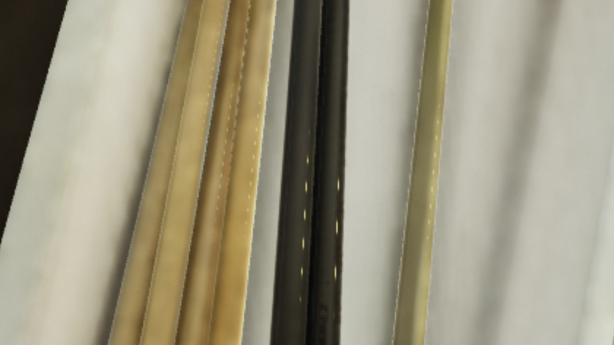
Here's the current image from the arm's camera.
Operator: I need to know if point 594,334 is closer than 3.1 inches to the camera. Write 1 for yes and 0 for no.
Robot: 0
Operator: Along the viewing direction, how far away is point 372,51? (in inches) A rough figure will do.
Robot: 9
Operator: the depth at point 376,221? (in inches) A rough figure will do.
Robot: 9
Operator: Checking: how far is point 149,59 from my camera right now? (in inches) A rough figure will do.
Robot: 8
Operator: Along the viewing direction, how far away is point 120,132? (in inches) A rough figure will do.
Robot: 8
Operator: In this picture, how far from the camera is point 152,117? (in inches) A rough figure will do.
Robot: 9
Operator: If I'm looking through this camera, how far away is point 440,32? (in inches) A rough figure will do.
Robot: 9
